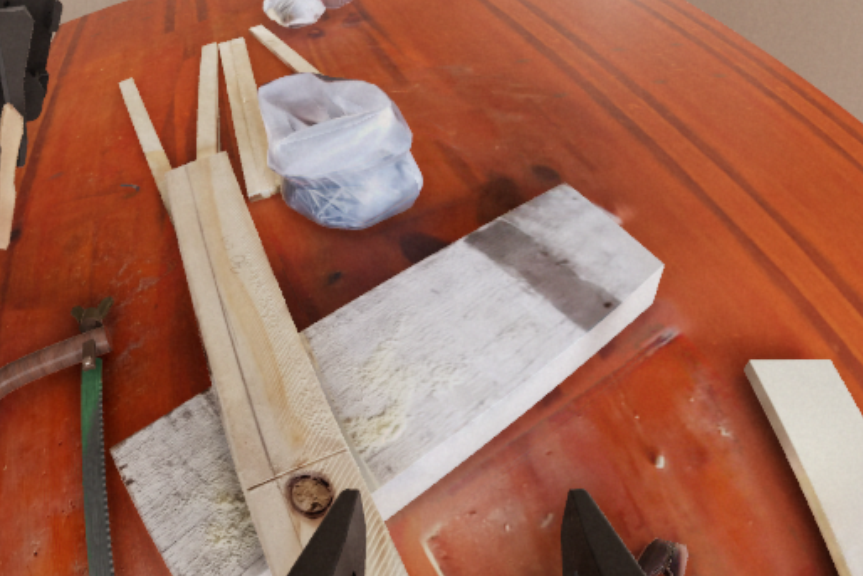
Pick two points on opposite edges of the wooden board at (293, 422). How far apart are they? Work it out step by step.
True size ~ 4.6 cm
Endpoints: (230, 450), (328, 407)
Size in the image = sqrt((328 - 230)**2 + (450 - 407)**2) = 107 px
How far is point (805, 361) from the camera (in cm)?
31.6
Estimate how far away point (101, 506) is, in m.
0.270
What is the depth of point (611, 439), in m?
0.307
